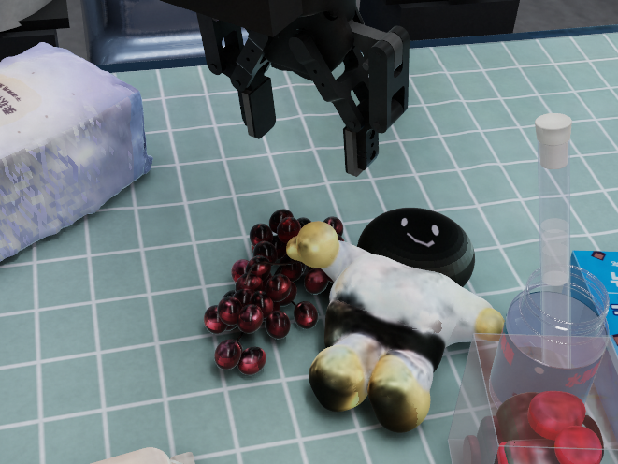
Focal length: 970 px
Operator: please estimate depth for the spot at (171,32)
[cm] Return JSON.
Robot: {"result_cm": 103.5}
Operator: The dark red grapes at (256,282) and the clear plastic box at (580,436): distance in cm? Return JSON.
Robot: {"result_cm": 25.9}
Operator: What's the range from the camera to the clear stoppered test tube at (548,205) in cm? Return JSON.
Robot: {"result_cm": 56.2}
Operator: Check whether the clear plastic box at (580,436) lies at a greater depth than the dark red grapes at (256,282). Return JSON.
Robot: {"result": false}
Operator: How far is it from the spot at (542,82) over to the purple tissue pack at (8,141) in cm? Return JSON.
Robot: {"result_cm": 51.7}
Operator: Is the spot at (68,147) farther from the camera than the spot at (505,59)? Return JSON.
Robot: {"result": false}
